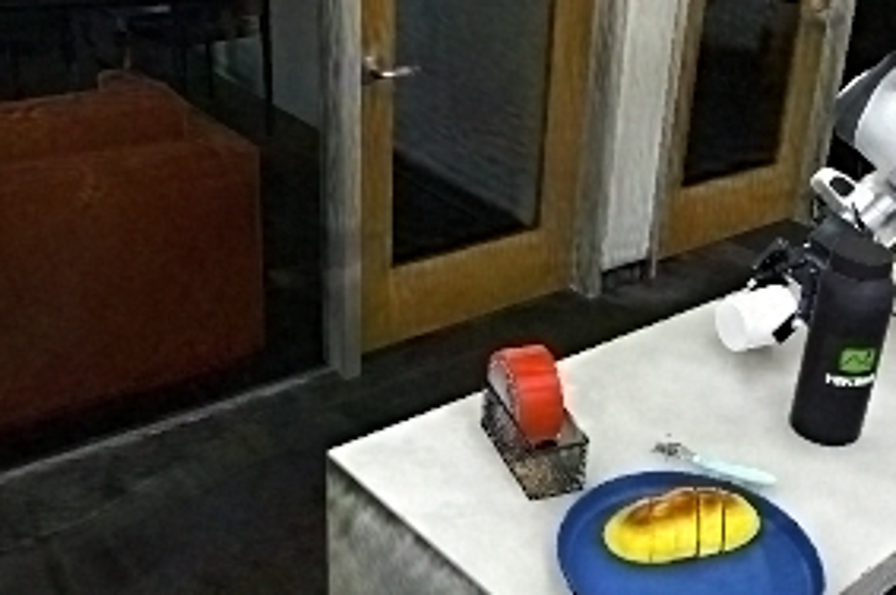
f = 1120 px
Looking at the picture, what's the actual width of the black bottle at (827, 368)? Use a full sentence. -> The real width of the black bottle at (827, 368) is roughly 0.3 feet.
The red tape roll at (530, 381) is how far from the black bottle at (827, 368)? Use a full sentence. -> Measured in 3D, the distance from the black bottle at (827, 368) to the red tape roll at (530, 381) is 1.1 feet.
